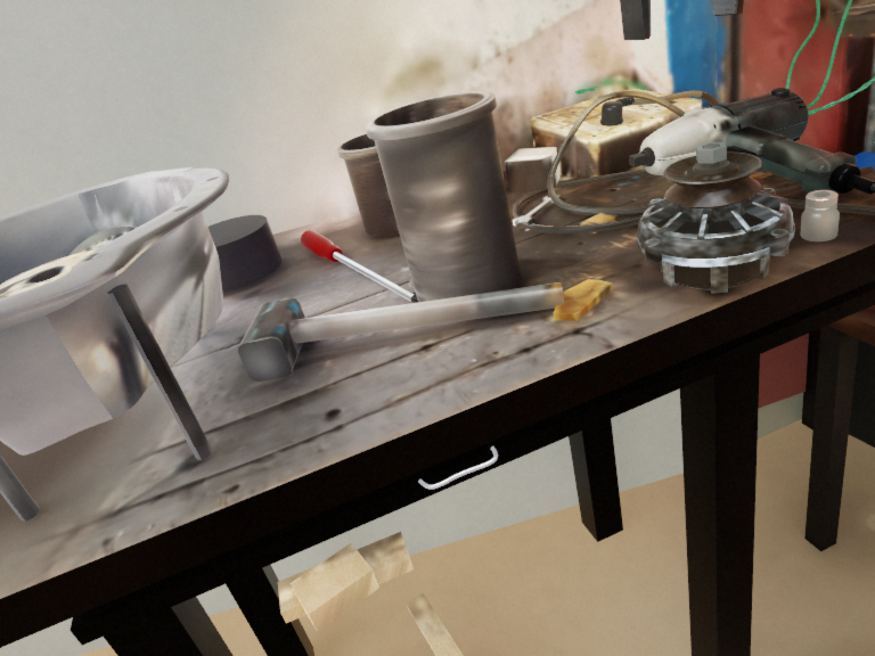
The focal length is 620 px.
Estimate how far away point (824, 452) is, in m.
1.031
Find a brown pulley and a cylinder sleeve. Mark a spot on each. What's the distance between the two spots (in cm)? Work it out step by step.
Brown pulley: pixel (727, 178), depth ≈ 50.0 cm
Cylinder sleeve: pixel (460, 190), depth ≈ 55.6 cm
Difference in the image plane ≈ 21.2 cm
Depth difference = 55.6 - 50.0 = 5.6 cm
Straight-line distance = √(difference in the image plane² + depth difference²) = √(21.2² + 5.6²) = 21.9 cm
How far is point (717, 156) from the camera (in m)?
0.504
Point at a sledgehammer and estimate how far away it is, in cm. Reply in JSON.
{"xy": [274, 328], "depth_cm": 57.3}
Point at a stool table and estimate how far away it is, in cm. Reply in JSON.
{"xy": [834, 423], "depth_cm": 99.1}
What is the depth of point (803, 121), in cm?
77.4
